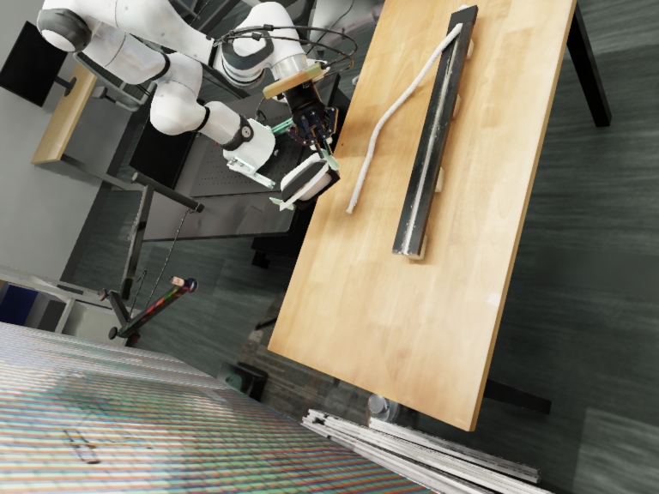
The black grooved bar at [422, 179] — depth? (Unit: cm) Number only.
103.7
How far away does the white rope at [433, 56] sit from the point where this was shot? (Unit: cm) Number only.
113.2
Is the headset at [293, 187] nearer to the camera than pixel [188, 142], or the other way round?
headset at [293, 187]
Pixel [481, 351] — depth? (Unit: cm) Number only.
86.1
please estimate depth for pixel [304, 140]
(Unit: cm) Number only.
103.5
